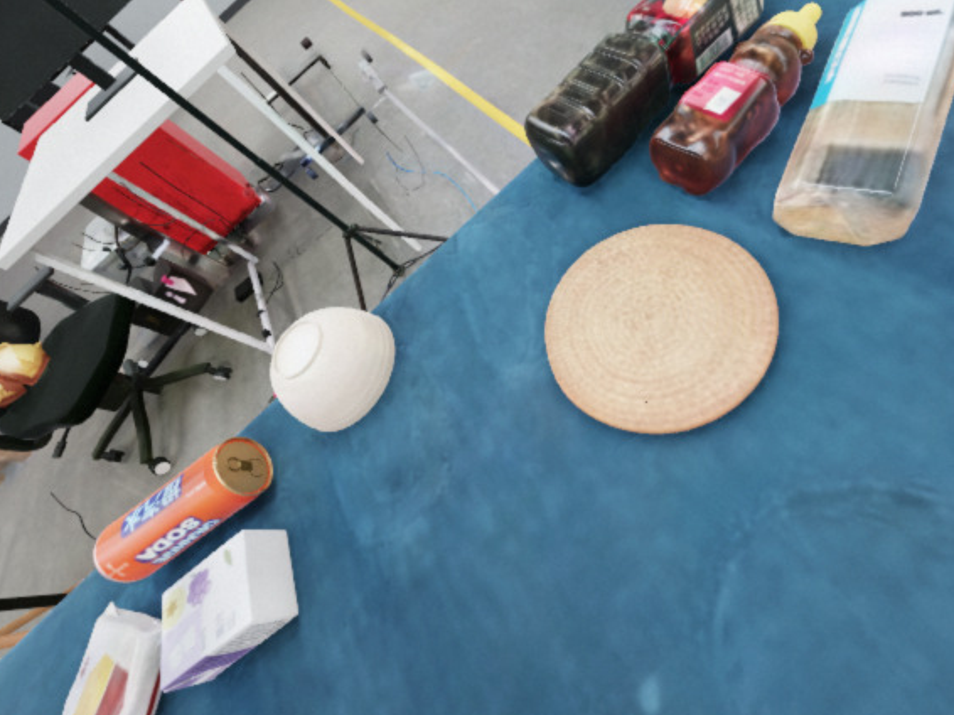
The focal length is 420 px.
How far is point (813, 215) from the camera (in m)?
0.26
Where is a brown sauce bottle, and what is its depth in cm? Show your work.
Location: (693, 142)
Opposite edges: (701, 81), (763, 139)
Size in pixels = √((763 - 701)² + (139 - 81)²) = 85 px
Actual size ≈ 6.1 cm
Depth = focal length · actual size / size in pixels = 420 · 6.1 / 85 = 30.1 cm
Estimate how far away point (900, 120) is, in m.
0.24
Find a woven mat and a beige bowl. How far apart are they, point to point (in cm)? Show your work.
Woven mat: pixel (643, 327), depth ≈ 29.1 cm
Beige bowl: pixel (309, 370), depth ≈ 34.6 cm
Difference across the image ≈ 25.8 cm
Depth difference = 34.6 - 29.1 = 5.5 cm
Straight-line distance = √(difference across the image² + depth difference²) = √(25.8² + 5.5²) = 26.4 cm
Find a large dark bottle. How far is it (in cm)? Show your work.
Location: (671, 31)
Opposite edges: (625, 20), (688, 84)
Size in pixels = √((688 - 625)² + (84 - 20)²) = 90 px
Actual size ≈ 7.7 cm
Depth = focal length · actual size / size in pixels = 420 · 7.7 / 90 = 35.9 cm
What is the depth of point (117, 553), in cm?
35.0
